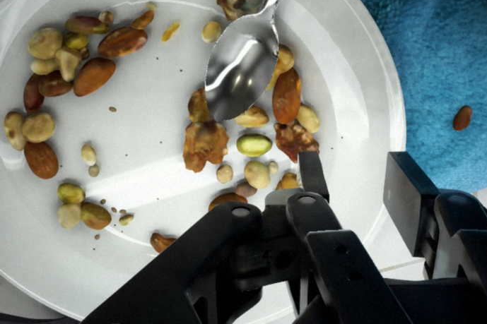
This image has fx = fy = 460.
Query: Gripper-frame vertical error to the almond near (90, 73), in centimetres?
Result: up by 3.0 centimetres
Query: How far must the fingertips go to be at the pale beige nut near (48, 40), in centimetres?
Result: around 13.5 centimetres
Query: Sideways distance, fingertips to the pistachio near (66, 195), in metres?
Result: left by 0.127 metres
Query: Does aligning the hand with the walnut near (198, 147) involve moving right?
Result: nope
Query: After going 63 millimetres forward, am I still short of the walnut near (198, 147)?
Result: nope
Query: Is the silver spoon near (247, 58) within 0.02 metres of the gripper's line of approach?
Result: nope
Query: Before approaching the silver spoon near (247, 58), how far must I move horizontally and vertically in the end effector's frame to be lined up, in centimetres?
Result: left by 3.9 centimetres; up by 3.6 centimetres
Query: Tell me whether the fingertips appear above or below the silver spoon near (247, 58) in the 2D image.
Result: below
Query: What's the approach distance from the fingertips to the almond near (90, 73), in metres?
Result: around 0.041 metres
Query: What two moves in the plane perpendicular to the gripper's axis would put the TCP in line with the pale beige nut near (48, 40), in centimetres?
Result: left by 12.1 centimetres; up by 4.4 centimetres
